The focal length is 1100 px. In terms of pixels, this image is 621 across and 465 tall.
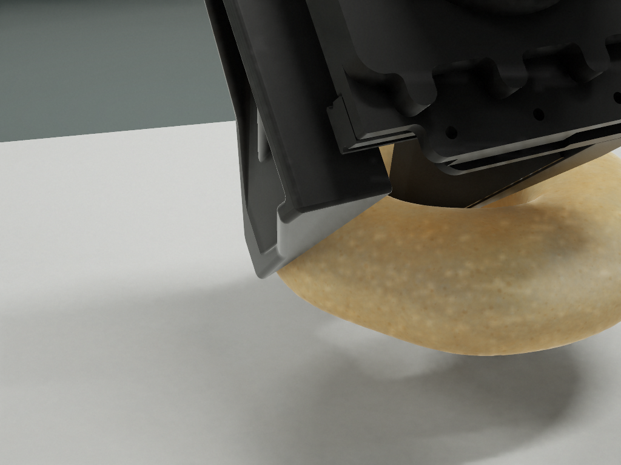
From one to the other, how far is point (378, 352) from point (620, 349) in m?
0.071

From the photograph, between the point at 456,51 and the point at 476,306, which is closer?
the point at 456,51

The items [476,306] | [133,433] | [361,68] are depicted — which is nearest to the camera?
[361,68]

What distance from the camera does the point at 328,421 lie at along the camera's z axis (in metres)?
0.285

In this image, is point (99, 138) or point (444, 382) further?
point (99, 138)

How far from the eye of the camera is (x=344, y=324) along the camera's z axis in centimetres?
33.0

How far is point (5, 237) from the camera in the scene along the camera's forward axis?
38.2cm

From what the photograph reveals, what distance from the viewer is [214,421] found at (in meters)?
0.285

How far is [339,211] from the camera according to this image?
0.692 feet

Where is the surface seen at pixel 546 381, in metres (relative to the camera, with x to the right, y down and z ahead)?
(0.065, 0.041, 0.303)

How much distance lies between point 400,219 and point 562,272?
3.9 cm

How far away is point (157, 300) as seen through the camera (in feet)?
1.126

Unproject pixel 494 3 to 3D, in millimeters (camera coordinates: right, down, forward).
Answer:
(32, -40, 194)

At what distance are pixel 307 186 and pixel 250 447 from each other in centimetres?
9.9

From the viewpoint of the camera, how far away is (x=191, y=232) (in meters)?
0.387

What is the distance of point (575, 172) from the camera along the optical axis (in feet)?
0.923

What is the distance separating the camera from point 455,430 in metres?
0.282

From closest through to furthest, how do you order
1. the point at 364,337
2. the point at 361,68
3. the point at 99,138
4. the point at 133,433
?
the point at 361,68 < the point at 133,433 < the point at 364,337 < the point at 99,138

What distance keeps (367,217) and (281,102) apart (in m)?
0.062

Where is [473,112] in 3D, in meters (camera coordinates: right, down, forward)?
(0.029, -0.022, 0.197)

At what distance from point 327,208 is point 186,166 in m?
0.248

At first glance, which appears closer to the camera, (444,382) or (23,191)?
(444,382)

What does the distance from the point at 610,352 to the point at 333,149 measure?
14.9 cm
